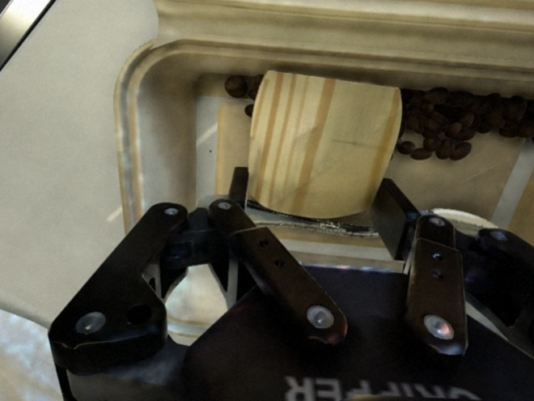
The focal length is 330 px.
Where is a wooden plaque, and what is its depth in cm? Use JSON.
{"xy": [298, 158], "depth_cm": 14.9}
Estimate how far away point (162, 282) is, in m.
0.113
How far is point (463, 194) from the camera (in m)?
0.188
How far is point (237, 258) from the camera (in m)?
0.097
